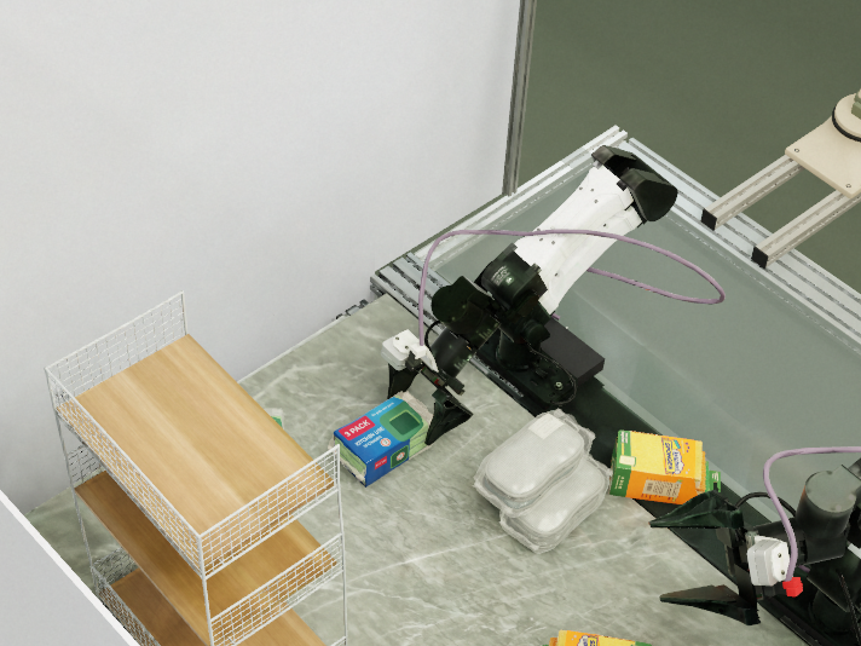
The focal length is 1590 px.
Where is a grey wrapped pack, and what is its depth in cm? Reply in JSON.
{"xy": [532, 530], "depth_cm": 220.4}
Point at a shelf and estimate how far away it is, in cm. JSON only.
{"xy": [183, 512], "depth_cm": 176.6}
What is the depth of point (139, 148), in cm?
203.3
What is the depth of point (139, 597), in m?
2.160
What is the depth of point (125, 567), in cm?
220.9
